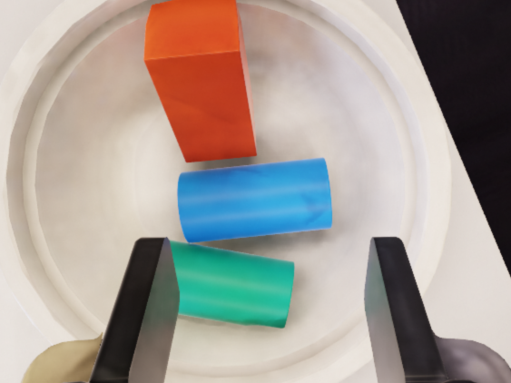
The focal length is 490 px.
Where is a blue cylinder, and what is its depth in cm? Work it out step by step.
Position in the image: (202, 203)
Opposite edges: (178, 208), (330, 192)
Apparent size = √((330 − 178)² + (208 − 192)²) = 153 px
Real size ≈ 5.8 cm
Distance = focal length × real size / apparent size = 490 × 5.8 / 153 = 18.6 cm
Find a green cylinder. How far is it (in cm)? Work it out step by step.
Position in the image: (261, 294)
Opposite edges: (220, 322), (233, 251)
Apparent size = √((233 − 220)² + (322 − 251)²) = 72 px
Real size ≈ 2.8 cm
Distance = focal length × real size / apparent size = 490 × 2.8 / 72 = 19.1 cm
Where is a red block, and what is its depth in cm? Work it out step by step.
Position in the image: (216, 81)
Opposite edges: (154, 86), (248, 72)
Apparent size = √((248 − 154)² + (86 − 72)²) = 95 px
Real size ≈ 3.3 cm
Distance = focal length × real size / apparent size = 490 × 3.3 / 95 = 17.0 cm
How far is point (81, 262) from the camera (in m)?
0.189
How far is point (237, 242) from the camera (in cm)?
21.9
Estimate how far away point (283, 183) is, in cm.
18.7
